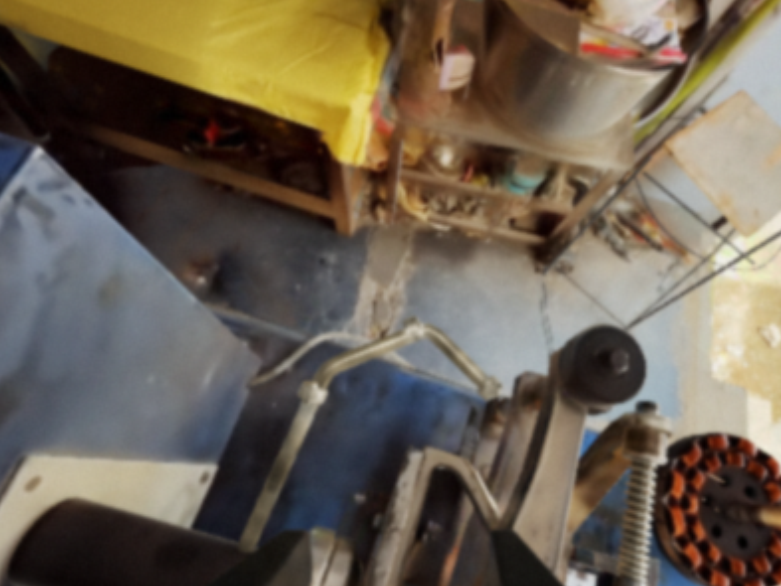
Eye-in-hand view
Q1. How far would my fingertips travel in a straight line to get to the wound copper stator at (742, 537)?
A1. around 15.6 in

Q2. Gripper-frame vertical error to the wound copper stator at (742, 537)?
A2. 7.3 in down

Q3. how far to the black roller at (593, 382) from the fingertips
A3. around 4.8 in

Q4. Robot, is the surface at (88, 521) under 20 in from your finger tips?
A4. yes

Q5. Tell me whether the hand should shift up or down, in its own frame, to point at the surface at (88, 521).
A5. down

